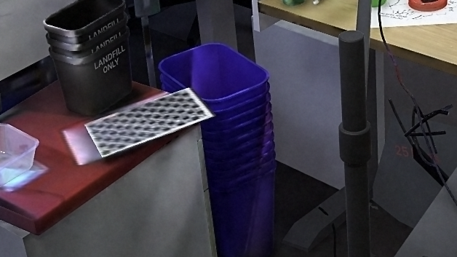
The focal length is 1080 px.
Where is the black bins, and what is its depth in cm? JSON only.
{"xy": [86, 54], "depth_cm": 252.8}
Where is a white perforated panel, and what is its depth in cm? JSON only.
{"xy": [153, 117], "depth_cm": 256.6}
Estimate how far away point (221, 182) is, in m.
2.79
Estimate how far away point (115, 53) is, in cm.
261.1
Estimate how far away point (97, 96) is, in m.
2.60
